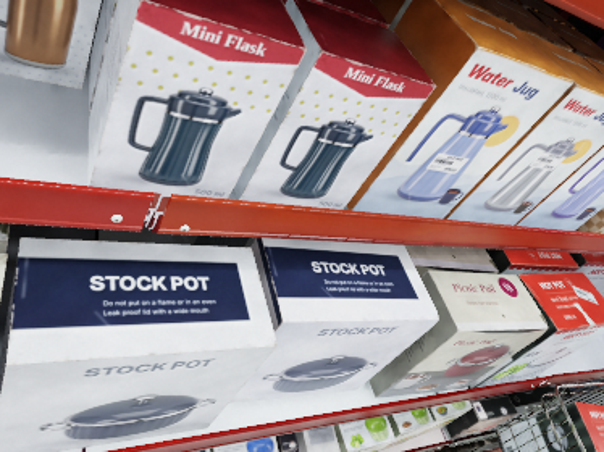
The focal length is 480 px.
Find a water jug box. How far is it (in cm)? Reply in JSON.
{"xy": [501, 194], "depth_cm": 64.1}
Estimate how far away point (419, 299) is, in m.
0.663
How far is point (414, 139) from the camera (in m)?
0.507
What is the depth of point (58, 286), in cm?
45.0
